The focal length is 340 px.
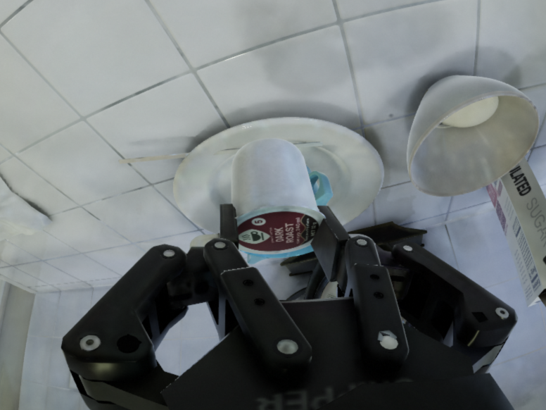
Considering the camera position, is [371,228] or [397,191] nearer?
[397,191]

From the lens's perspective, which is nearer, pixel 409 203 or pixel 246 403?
pixel 246 403

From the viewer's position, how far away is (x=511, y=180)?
30.6cm

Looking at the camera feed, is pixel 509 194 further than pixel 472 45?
Yes

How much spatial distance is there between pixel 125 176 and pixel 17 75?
156 millimetres

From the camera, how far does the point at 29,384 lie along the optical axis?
55.3 cm

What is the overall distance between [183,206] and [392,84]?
0.23 meters

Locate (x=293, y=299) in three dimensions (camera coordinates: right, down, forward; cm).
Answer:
(3.1, 13.4, 48.0)

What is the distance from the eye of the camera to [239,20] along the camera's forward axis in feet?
0.67

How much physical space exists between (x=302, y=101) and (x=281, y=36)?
6.4 cm

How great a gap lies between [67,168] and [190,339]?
345 mm

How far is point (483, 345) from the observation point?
3.50 inches

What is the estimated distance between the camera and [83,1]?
0.17 meters

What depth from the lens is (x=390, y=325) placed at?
3.31 inches

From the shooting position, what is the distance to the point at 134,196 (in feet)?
1.20

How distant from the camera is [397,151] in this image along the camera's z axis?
0.33 m

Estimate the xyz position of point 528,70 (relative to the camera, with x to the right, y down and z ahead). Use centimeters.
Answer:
(24.4, -12.0, 24.3)
